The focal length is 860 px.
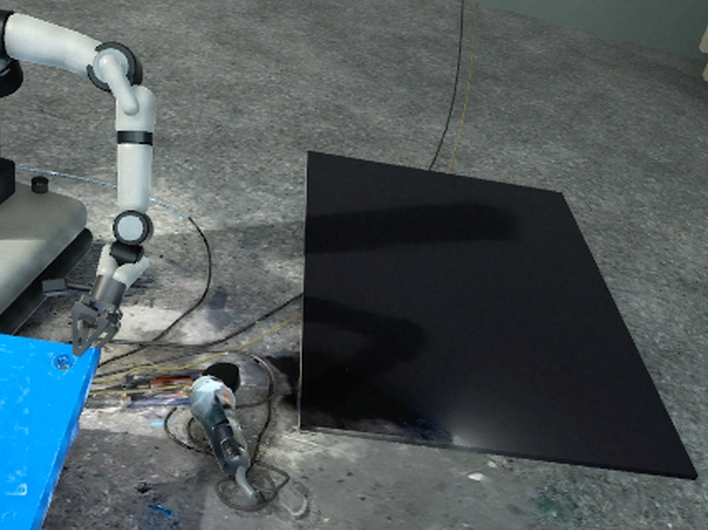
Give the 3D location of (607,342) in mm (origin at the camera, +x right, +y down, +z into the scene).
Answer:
(673, 204, 2299)

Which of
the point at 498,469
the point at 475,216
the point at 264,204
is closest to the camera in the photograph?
the point at 498,469

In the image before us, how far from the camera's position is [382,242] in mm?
2488

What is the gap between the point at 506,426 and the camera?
193.8 centimetres

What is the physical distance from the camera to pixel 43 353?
1477 millimetres

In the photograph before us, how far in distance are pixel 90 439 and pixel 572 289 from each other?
4.693ft

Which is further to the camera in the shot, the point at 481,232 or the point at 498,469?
the point at 481,232

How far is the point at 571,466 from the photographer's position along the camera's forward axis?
6.225 ft

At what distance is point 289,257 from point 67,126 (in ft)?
3.032

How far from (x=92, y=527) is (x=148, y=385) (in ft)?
1.209

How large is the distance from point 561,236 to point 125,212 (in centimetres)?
162.7

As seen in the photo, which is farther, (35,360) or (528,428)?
(528,428)

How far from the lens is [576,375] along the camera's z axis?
2149 mm

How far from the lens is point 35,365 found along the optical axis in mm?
1452

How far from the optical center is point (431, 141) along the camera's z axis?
10.452 ft

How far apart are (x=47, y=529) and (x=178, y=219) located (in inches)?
42.85

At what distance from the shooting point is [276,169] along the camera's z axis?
9.061 ft

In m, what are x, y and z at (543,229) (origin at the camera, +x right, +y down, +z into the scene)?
(0.601, -0.114, 2.753)

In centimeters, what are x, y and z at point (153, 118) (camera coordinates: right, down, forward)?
(-35.7, -26.1, 152.2)

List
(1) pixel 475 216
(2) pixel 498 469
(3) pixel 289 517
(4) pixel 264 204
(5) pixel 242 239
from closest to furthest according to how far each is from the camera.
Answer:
(3) pixel 289 517 < (2) pixel 498 469 < (5) pixel 242 239 < (4) pixel 264 204 < (1) pixel 475 216

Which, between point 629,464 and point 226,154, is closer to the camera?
point 629,464

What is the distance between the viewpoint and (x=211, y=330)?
6.684ft

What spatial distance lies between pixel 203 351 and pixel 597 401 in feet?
3.103
